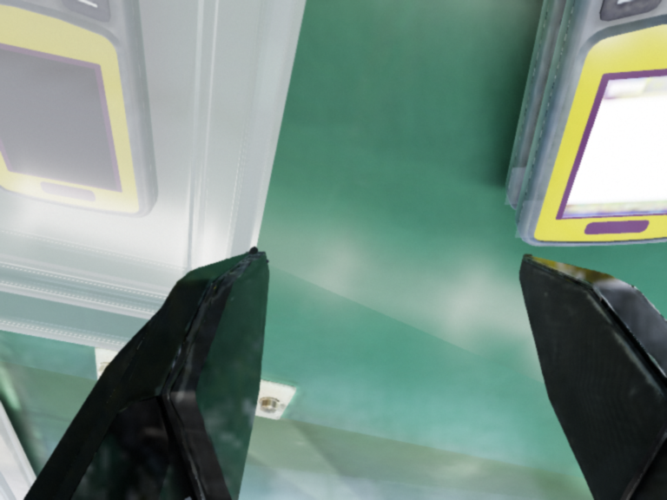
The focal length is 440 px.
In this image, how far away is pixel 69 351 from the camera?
0.750ft

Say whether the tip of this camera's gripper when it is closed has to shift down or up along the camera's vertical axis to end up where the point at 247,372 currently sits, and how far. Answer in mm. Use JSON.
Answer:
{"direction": "down", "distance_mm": 20}

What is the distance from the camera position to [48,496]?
0.167 feet

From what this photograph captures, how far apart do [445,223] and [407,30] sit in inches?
2.63

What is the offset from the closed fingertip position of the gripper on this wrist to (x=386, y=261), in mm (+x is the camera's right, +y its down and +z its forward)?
(7, 2, 63)

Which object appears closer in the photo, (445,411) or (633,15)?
(633,15)

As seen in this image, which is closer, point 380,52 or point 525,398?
point 380,52

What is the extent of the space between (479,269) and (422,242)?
27mm

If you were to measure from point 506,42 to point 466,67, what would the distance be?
1.1 centimetres

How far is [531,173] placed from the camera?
0.367ft

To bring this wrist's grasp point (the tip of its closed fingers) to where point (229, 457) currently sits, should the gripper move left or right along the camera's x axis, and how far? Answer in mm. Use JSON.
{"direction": "left", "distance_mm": 30}

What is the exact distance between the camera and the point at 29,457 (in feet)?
1.140

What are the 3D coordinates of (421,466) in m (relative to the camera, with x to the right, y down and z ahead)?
(0.064, 0.157, 0.316)

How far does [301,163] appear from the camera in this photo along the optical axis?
0.139 metres

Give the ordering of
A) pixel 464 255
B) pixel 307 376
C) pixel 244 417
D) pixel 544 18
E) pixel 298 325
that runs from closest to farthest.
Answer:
1. pixel 244 417
2. pixel 544 18
3. pixel 464 255
4. pixel 298 325
5. pixel 307 376

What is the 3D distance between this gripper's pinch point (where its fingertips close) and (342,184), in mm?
47

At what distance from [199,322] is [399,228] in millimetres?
102

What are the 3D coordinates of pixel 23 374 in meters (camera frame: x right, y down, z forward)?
(-0.178, 0.071, 0.250)

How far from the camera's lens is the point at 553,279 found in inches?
3.31

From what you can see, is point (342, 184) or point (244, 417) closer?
point (244, 417)

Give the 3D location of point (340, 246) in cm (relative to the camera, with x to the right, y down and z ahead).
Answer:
(0.3, -0.1, 16.4)

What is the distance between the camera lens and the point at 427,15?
107 mm

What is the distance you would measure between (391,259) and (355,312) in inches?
1.41

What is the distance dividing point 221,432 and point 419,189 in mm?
103

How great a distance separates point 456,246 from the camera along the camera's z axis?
161 mm

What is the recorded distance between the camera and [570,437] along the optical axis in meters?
0.077

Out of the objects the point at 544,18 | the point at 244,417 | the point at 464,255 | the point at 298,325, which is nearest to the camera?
the point at 244,417
